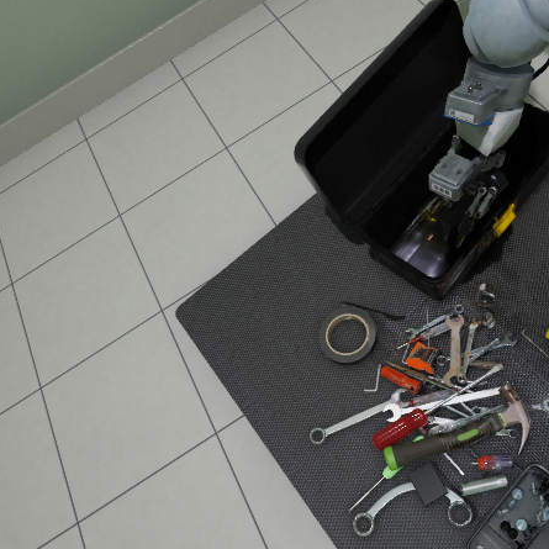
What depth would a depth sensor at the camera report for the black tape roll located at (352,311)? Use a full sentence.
The camera's distance to the black tape roll located at (352,311) comes out to 1013 mm.
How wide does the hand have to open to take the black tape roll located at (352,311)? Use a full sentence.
The width of the black tape roll located at (352,311) is 110 mm.
